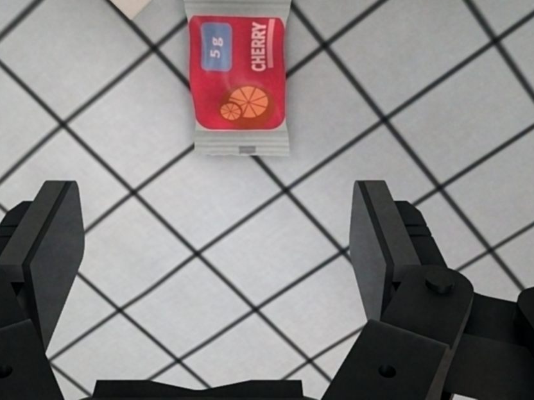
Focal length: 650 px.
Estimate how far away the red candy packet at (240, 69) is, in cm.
23.3
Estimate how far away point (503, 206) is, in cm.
26.1
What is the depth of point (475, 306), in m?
0.119
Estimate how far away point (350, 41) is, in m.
0.233
